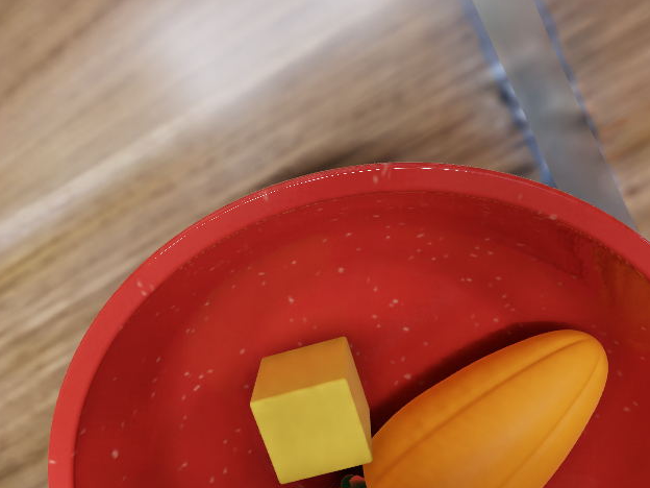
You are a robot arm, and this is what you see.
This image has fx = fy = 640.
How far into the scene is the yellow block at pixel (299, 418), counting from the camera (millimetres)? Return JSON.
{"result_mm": 170}
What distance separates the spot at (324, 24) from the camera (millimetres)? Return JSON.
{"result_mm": 171}
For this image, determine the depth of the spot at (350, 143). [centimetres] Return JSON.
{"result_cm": 18.0}
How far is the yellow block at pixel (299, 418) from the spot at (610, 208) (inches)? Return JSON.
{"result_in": 4.2}
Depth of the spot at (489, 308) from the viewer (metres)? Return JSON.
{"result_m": 0.188}
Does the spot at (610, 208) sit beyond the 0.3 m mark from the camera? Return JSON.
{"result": false}
